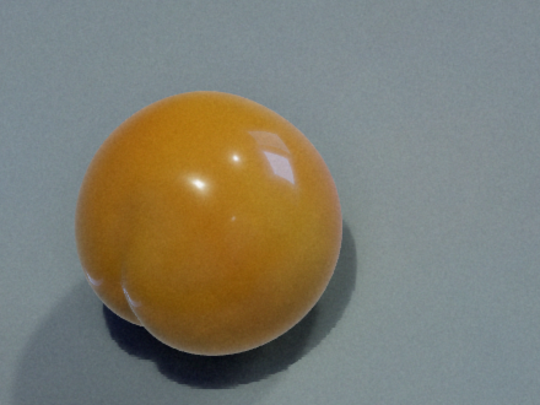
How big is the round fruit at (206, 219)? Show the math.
Real size ≈ 6.0 cm
Opposite edges: (95, 153), (324, 290)
Size in the image = √((324 - 95)² + (290 - 153)²) = 267 px
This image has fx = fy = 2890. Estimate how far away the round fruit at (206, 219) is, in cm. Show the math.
Distance from the camera = focal length × real size / size in the image = 2890 × 6.0 / 267 = 64.9 cm
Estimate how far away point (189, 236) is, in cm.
63.3
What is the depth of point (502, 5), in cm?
71.3
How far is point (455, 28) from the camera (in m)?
0.713
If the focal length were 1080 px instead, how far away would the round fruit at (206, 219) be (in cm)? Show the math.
Distance from the camera = focal length × real size / size in the image = 1080 × 6.0 / 267 = 24.3 cm
